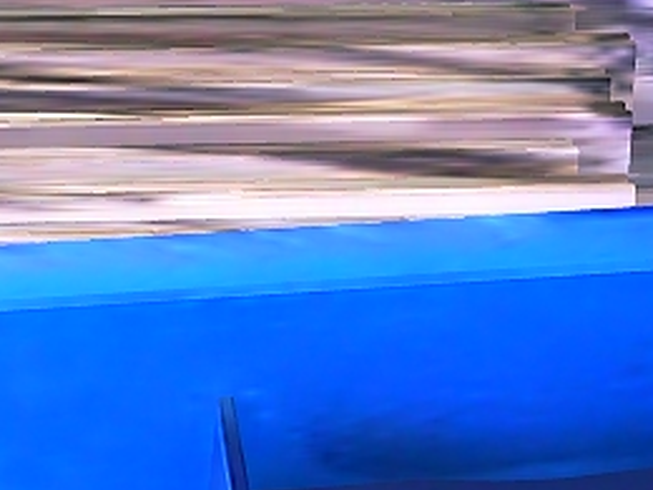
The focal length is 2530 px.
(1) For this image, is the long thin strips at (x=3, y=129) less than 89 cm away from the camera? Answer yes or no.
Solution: Yes.
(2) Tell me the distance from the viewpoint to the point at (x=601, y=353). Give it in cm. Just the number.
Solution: 35.0
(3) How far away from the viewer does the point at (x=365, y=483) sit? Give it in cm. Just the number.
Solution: 36.5
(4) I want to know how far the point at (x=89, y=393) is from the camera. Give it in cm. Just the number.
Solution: 33.9
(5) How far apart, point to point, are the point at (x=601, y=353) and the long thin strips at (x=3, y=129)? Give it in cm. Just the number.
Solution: 10.6
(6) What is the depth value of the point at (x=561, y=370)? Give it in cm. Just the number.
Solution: 35.1
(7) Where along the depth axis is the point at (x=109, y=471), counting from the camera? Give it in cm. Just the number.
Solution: 35.3
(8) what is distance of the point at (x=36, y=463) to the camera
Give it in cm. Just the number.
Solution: 35.0
